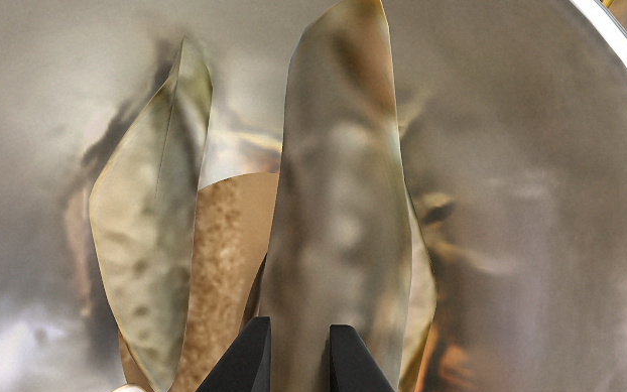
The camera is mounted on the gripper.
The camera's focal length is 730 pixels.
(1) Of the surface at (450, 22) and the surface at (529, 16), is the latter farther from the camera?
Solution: No
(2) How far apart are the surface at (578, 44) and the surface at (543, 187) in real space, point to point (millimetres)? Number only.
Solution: 61
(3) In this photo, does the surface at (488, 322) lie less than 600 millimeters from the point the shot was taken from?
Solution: Yes
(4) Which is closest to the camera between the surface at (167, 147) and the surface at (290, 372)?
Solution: surface at (290, 372)
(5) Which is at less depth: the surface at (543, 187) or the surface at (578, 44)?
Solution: surface at (578, 44)
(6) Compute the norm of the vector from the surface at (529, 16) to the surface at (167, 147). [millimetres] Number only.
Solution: 140
